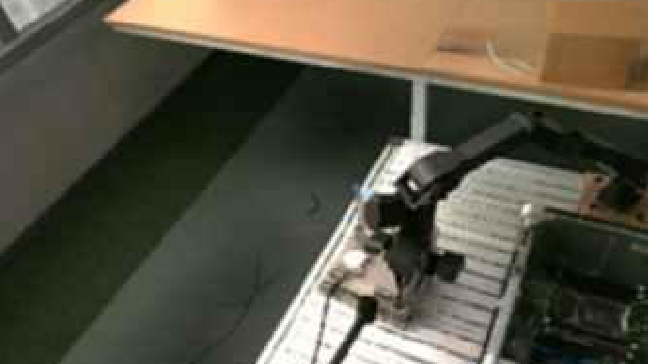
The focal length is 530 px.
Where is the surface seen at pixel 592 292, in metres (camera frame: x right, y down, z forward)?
(0.523, 0.218, 1.040)

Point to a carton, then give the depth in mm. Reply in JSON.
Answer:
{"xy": [601, 49], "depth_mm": 1590}

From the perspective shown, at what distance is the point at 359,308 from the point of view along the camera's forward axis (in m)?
0.550

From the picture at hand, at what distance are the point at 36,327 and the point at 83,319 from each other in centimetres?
20.3

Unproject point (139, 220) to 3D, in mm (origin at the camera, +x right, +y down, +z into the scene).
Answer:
(-901, 189, 2576)

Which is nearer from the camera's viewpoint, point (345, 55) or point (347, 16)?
point (345, 55)

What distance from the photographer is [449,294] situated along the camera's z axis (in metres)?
1.106

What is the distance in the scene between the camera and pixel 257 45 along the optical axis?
2136 mm

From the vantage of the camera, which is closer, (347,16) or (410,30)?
(410,30)

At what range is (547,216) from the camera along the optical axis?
3.311 feet

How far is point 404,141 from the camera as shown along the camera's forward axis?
1.480m

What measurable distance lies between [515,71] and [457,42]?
26.6cm

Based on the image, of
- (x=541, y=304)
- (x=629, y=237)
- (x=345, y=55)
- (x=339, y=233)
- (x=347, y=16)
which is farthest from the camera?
(x=347, y=16)

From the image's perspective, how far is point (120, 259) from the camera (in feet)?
7.885

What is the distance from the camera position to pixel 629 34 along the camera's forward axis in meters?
1.555

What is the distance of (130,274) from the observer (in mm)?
2328

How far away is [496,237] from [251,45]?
1.336 meters

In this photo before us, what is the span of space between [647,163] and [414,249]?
0.537 metres
